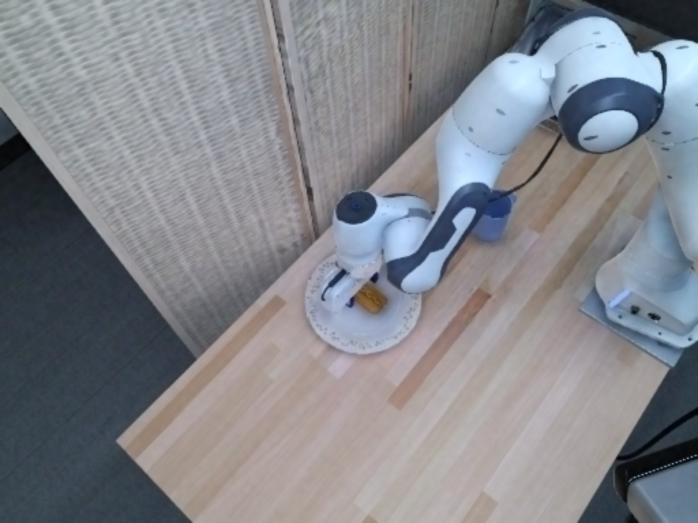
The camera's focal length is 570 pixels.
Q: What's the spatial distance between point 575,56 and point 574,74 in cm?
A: Roughly 2.8 cm
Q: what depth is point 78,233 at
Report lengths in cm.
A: Roughly 235.7 cm
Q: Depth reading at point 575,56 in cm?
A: Roughly 71.3 cm
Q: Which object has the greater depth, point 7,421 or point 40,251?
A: Point 40,251
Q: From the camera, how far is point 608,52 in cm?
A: Roughly 69.5 cm
